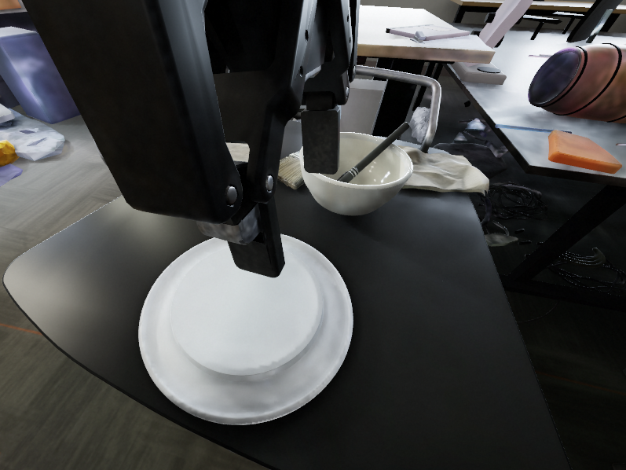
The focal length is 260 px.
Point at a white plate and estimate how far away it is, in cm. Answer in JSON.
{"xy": [224, 355], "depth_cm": 19.8}
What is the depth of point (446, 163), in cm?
40.9
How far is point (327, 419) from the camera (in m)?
0.184
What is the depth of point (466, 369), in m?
0.209
